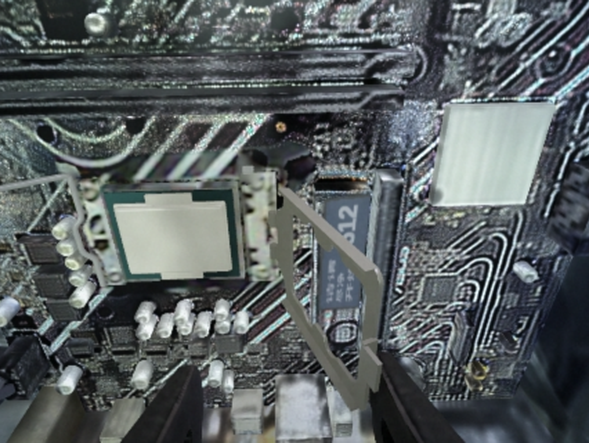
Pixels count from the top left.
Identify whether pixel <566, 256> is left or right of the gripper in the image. right
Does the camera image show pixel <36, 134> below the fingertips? no
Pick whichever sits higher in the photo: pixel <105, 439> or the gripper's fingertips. the gripper's fingertips
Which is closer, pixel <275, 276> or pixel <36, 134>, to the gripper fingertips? pixel <275, 276>
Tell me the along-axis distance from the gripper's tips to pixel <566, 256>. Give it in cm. 5.4 cm
